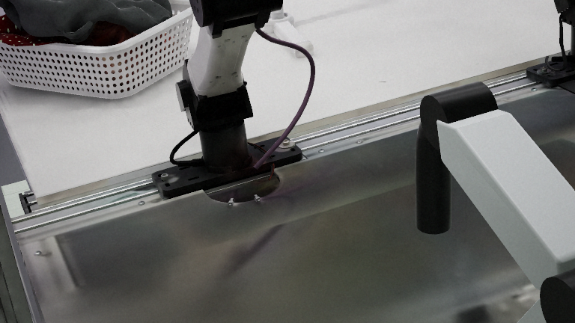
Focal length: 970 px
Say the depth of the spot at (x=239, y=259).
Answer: 1.11 m
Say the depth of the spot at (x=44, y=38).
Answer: 1.62 m
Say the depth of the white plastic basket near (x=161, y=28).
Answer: 1.62 m
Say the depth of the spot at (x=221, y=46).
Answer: 1.11 m
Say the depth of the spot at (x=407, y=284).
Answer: 1.02 m
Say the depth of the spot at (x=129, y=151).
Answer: 1.43 m
